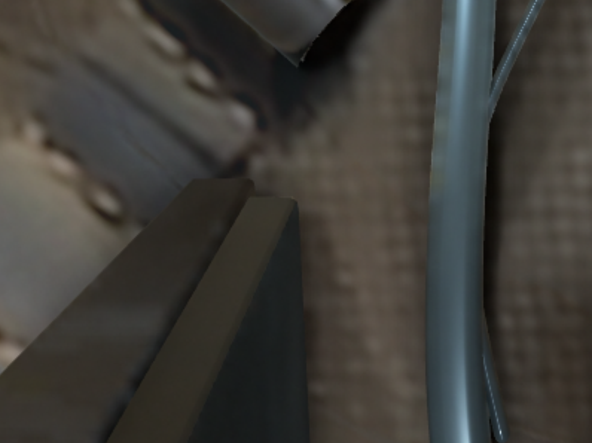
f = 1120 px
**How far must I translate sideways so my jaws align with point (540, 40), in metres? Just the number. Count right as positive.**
+0.006

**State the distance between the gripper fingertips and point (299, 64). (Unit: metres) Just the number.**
0.022

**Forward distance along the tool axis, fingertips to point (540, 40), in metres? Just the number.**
0.006

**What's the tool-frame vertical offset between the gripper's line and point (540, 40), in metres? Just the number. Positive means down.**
-0.020

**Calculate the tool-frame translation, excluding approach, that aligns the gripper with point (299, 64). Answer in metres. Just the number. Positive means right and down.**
(-0.011, -0.018)

